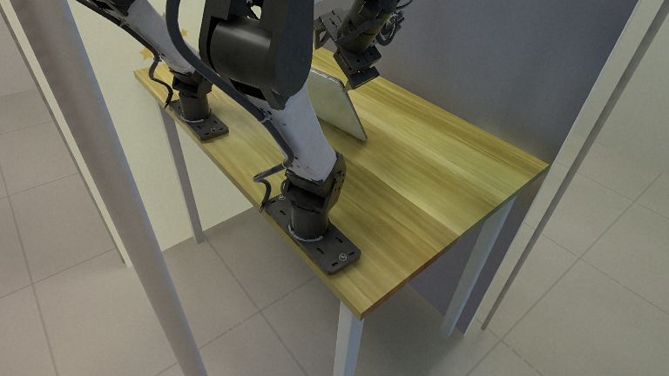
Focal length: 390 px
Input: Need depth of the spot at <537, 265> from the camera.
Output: around 5.2 ft
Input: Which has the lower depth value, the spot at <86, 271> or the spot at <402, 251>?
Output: the spot at <402, 251>
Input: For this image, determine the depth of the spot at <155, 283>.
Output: around 0.7 ft
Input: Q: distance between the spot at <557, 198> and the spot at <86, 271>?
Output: around 5.3 ft
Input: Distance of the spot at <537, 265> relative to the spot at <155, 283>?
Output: around 5.5 ft
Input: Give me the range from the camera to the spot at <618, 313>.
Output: around 4.7 ft
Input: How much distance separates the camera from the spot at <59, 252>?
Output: around 5.0 ft
